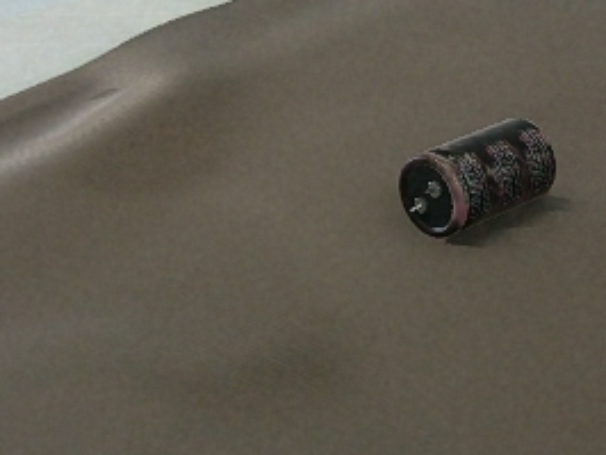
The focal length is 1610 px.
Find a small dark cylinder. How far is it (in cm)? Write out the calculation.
Location: (502, 171)
Opposite edges: (403, 207), (551, 146)
Apparent size = sqrt((551 - 403)^2 + (207 - 146)^2) = 160 px
Real size ≈ 5.5 cm
Depth = focal length * real size / apparent size = 1610 * 5.5 / 160 = 55.3 cm
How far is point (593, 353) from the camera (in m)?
0.477
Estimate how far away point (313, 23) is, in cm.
72.5
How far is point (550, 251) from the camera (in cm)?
52.9
